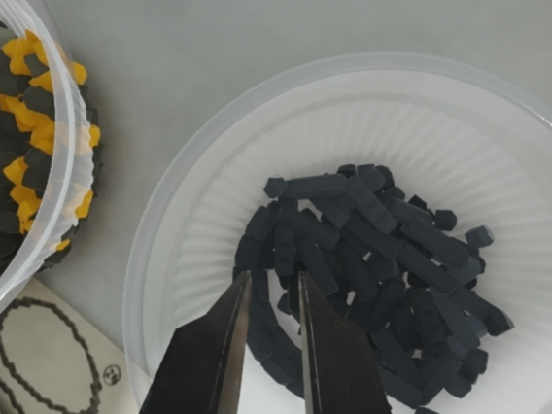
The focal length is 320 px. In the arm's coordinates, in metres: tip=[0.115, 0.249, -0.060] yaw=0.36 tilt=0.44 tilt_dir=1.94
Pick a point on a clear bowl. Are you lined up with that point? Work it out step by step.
Clear bowl: pixel (22, 7)
Where the gripper would land: (277, 267)
Gap right in the image ≈ -0.081 m
Gap up in the image ≈ 0.087 m
Image right, in the arm's axes = (cos(yaw), sin(yaw)) = (cos(0.36), sin(0.36)) = (0.936, 0.352)
Image up, in the arm's axes = (-sin(yaw), cos(yaw)) = (-0.352, 0.936)
Move = gap right × image right + gap up × image up = -0.081 × (0.936, 0.352) + 0.087 × (-0.352, 0.936) = (-0.106, 0.053) m
Target = tip + move = (0.115, 0.249) + (-0.106, 0.053) = (0.009, 0.302) m
Length of the move = √((-0.106)² + 0.053²) = 0.119 m
Lined up (within 0.02 m)? 0.119 ≥ 0.02, so no
